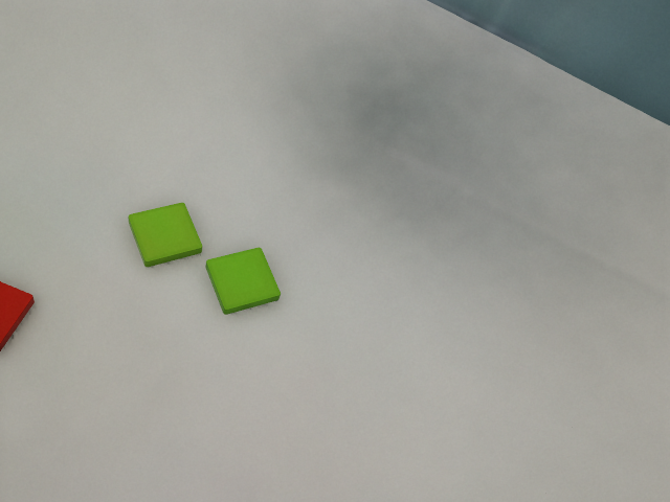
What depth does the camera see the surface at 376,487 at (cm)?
27.6 centimetres
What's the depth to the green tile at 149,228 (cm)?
31.0 centimetres
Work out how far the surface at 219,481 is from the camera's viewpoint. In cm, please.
26.5 centimetres
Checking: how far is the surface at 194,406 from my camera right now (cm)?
27.8 centimetres
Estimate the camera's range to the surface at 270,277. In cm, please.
31.0 centimetres
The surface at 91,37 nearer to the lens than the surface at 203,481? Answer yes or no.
No
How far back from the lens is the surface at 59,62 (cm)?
35.7 centimetres
